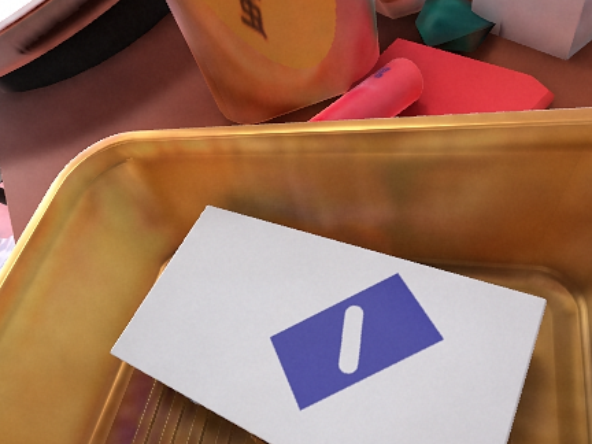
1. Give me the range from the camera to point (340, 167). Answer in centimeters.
13.6
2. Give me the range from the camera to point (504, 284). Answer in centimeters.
14.0
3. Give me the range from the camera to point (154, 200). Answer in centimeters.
16.8
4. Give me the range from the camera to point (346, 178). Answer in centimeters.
13.8
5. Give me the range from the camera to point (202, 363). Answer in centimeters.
11.7
